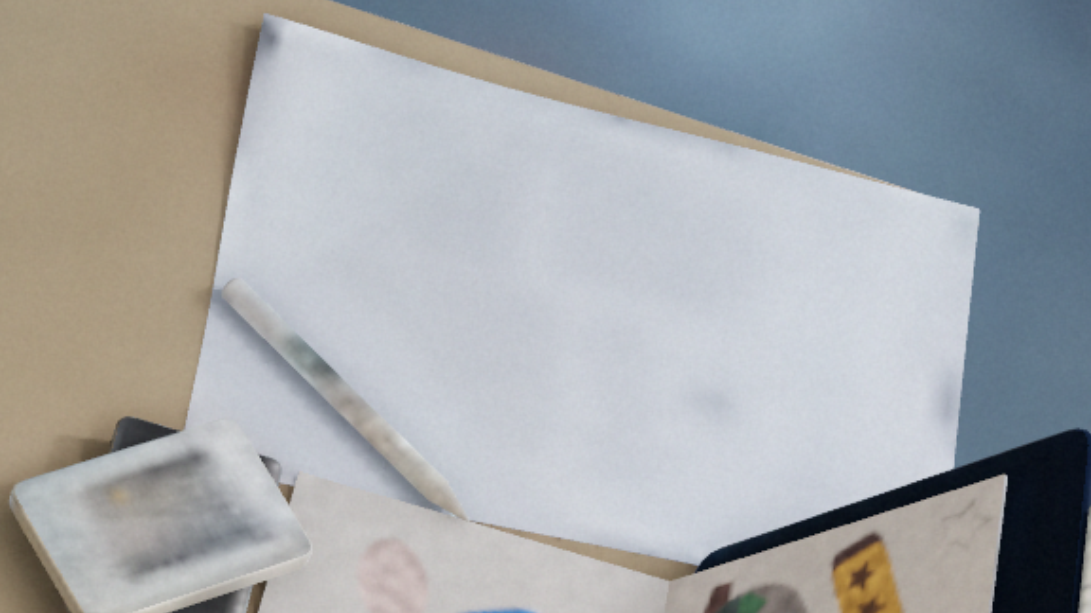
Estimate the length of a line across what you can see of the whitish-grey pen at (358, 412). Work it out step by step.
Physical span ~ 13.2 cm
Edges: (227, 282), (467, 521)
Apparent span = sqrt((467 - 227)**2 + (521 - 282)**2) = 339 px
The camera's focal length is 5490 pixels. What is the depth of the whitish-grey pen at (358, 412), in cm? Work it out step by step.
Distance = focal length * physical span / apparent span = 5490 * 13.2 / 339 = 213.8 cm
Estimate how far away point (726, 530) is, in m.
2.09
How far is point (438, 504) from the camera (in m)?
2.04
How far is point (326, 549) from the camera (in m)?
2.02
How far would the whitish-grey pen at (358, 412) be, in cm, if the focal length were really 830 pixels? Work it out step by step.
Distance = focal length * physical span / apparent span = 830 * 13.2 / 339 = 32.3 cm
